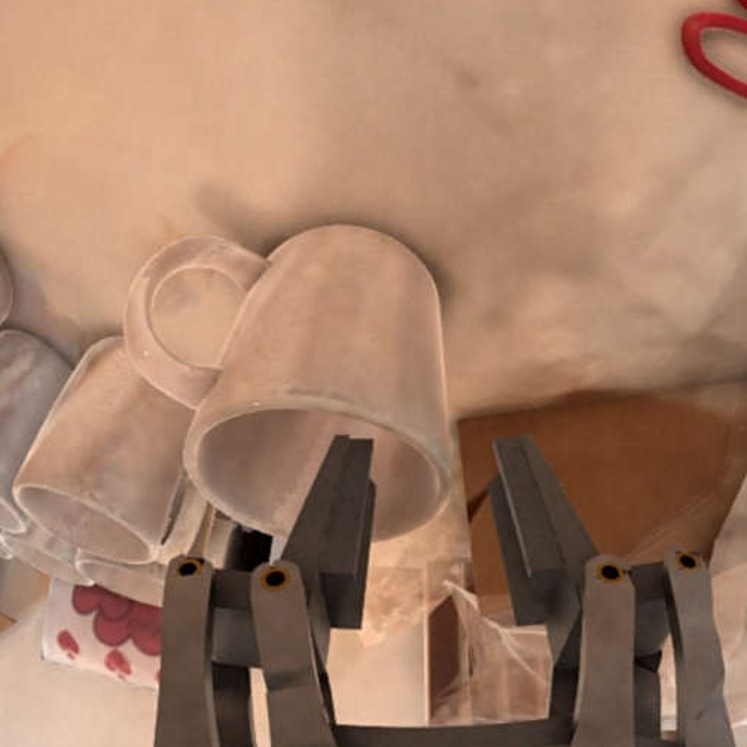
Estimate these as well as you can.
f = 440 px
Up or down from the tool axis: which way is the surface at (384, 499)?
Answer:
down
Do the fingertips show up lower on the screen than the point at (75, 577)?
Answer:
no
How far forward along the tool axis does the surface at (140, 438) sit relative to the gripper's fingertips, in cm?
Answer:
about 2.9 cm
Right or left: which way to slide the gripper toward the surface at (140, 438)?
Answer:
left
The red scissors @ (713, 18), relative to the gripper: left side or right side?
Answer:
right
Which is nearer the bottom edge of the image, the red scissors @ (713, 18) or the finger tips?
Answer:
the finger tips
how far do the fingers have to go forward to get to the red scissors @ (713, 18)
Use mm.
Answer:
about 10 mm
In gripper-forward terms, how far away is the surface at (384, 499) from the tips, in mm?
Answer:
about 10 mm
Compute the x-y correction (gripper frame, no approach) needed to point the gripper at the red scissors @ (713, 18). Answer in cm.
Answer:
9.1 cm right, then 15.8 cm up
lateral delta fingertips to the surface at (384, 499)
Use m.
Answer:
0.017 m left
